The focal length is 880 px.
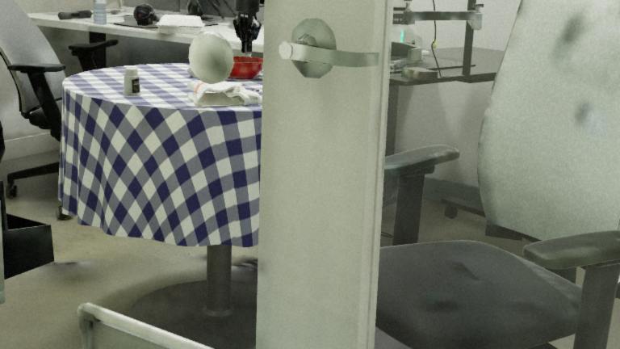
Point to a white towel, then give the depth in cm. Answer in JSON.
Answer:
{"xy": [242, 96], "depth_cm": 223.0}

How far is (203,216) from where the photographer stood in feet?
7.27

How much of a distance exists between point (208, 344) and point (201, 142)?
2.225ft

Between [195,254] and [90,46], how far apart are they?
1.33 metres

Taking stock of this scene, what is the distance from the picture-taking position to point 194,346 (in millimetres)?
1184

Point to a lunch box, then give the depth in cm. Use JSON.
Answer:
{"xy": [183, 23], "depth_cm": 382.4}

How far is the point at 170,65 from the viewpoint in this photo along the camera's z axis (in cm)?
294.9

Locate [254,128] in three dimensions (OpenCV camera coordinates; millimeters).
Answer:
(-138, -114, 2188)

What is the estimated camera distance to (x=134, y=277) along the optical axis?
3.06m

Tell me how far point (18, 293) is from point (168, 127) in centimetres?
105.4

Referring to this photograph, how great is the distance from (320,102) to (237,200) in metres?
1.00

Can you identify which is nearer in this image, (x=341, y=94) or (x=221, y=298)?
(x=341, y=94)

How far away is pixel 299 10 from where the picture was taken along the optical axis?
124.8 cm

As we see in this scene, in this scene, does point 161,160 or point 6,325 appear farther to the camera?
point 6,325

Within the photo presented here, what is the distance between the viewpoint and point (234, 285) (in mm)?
2992

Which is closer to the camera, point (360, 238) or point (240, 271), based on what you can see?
point (360, 238)

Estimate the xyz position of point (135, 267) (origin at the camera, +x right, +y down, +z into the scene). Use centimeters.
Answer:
(-62.7, 33.2, 315.5)

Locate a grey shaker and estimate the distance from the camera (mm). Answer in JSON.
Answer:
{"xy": [131, 83], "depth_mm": 2317}

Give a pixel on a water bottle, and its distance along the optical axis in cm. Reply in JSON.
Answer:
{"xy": [99, 14], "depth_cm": 409.7}

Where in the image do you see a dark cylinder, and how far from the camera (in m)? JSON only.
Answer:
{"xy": [77, 14], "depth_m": 4.292}

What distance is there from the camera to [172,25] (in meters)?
3.81

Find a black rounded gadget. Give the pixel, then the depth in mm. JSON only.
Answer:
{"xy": [142, 16], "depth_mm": 4023}

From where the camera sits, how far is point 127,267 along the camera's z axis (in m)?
3.15
